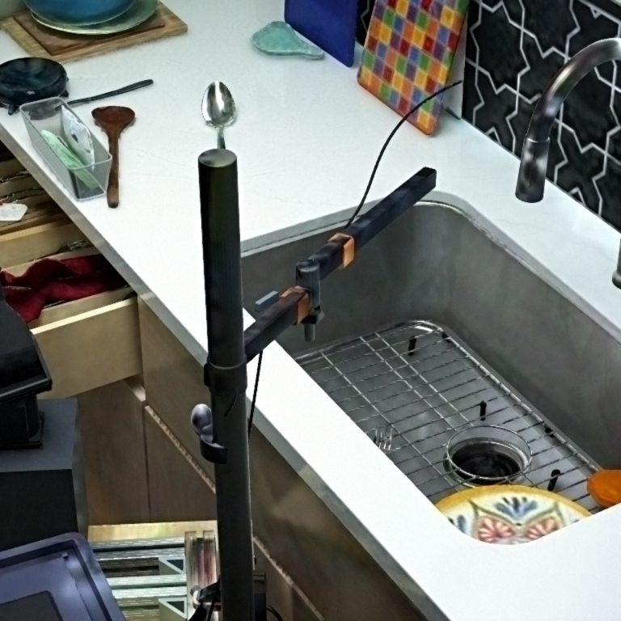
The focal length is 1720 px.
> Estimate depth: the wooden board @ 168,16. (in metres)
3.07 meters
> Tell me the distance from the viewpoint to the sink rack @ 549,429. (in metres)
2.46 meters
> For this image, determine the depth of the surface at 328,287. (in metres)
2.60 meters
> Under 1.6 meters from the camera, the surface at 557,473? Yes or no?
no
